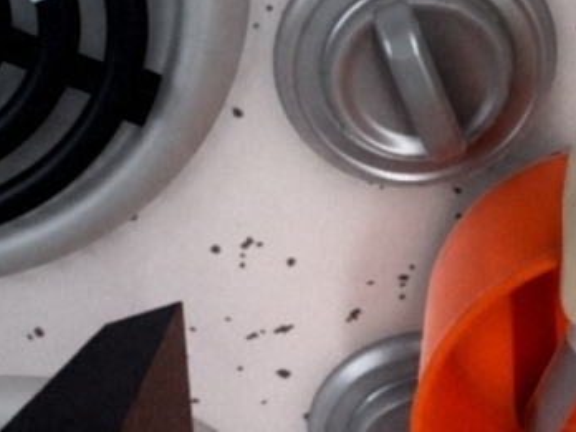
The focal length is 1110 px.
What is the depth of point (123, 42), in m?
0.196
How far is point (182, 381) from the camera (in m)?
0.120
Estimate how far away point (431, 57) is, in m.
0.211
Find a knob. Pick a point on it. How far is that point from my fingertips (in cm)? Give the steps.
Where the fingertips would meet: pixel (443, 398), depth ≈ 12.4 cm
Knob: pixel (446, 7), depth ≈ 20.4 cm
Forward = object depth - fingertip depth = 20.4 - 12.4 = 8.0 cm
Right of the fingertips ≈ 0.2 cm
Down from the fingertips ≈ -5.3 cm
Distance = √(forward² + right² + down²) = √(8.0² + 0.2² + (-5.3)²) = 9.6 cm
